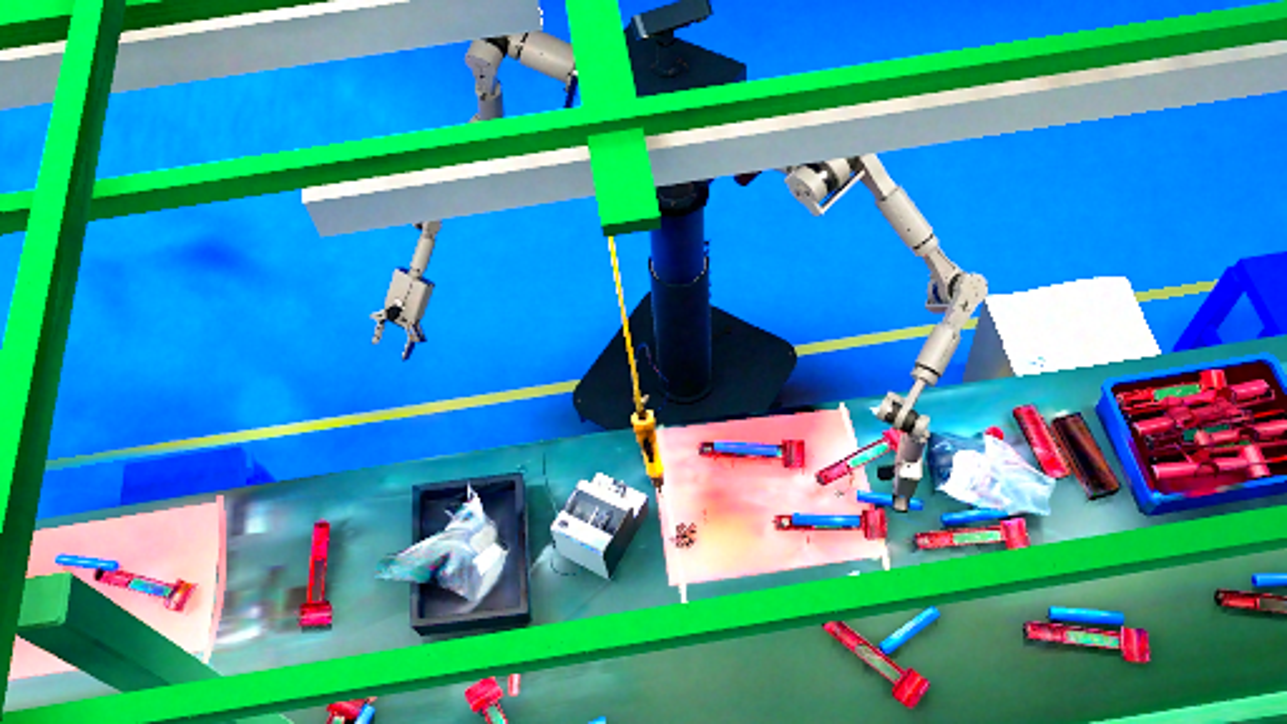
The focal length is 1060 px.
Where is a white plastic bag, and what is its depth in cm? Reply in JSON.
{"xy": [1024, 486], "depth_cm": 219.0}
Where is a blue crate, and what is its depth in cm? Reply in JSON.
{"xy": [1182, 418], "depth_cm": 227.8}
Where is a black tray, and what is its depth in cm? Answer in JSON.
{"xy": [428, 609], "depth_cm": 223.9}
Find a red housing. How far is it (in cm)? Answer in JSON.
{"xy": [478, 692], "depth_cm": 215.4}
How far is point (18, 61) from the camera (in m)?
1.28
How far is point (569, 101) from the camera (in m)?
2.26
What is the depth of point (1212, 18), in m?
1.14
